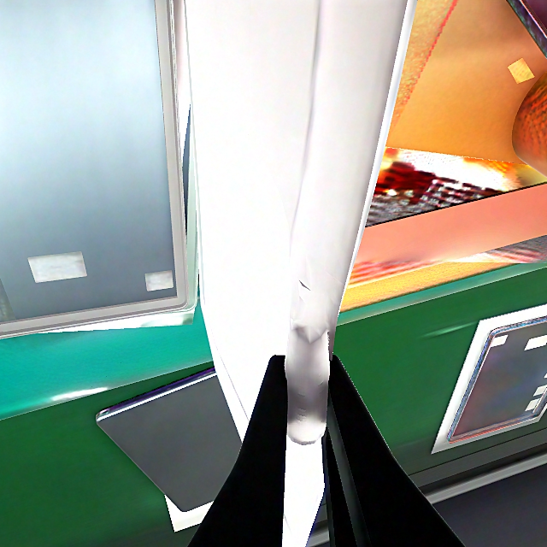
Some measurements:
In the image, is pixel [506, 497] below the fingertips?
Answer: Yes
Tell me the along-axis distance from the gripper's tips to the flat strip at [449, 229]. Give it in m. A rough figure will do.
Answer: Roughly 0.26 m
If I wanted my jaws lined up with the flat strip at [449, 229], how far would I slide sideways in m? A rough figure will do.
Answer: 0.14 m to the right
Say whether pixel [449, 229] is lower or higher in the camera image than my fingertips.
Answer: Higher
